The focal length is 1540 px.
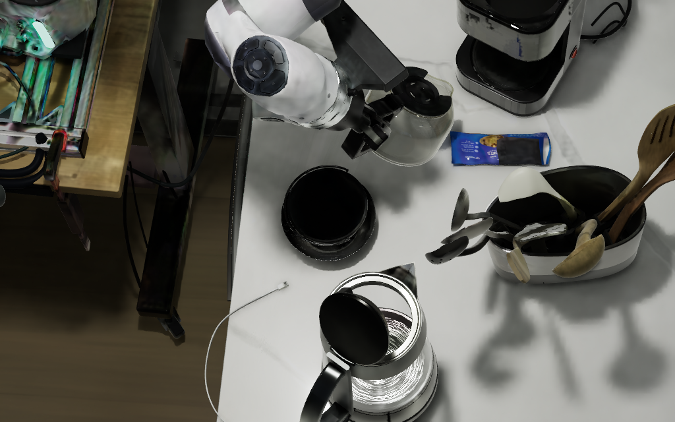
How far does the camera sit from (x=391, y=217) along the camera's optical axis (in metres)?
2.166

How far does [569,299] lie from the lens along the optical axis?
210.2cm

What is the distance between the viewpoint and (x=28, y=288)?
10.324 feet

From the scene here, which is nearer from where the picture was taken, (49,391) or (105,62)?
(105,62)

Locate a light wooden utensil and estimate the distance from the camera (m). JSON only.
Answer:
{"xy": [657, 152], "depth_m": 1.939}

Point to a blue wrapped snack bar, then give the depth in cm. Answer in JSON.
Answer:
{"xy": [492, 149], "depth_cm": 218.4}

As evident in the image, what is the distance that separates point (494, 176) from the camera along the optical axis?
2.180m

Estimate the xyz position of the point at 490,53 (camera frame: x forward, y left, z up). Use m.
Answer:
(2.208, -0.219, 0.226)

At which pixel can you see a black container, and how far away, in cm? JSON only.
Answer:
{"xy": [320, 219], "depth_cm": 216.5}

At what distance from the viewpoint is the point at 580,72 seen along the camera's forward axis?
2.235m

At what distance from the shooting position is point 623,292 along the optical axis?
2.101m

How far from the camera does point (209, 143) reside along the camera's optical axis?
9.646 feet

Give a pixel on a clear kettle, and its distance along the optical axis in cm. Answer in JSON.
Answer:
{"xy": [368, 367], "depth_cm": 184.2}

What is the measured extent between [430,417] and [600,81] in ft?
1.827

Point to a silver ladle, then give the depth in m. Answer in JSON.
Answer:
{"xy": [457, 213], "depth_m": 1.894}

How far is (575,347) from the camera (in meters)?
2.076

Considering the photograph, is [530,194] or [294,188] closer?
[530,194]

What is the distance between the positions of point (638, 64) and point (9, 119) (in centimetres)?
97.8

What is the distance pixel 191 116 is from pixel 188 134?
0.115 meters

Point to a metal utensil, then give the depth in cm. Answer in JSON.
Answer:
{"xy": [534, 234], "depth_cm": 194.5}

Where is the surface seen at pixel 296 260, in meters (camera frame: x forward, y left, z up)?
(2.150, 0.057, -0.069)

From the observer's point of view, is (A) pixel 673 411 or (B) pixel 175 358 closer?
(A) pixel 673 411

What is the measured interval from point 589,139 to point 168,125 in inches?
35.83
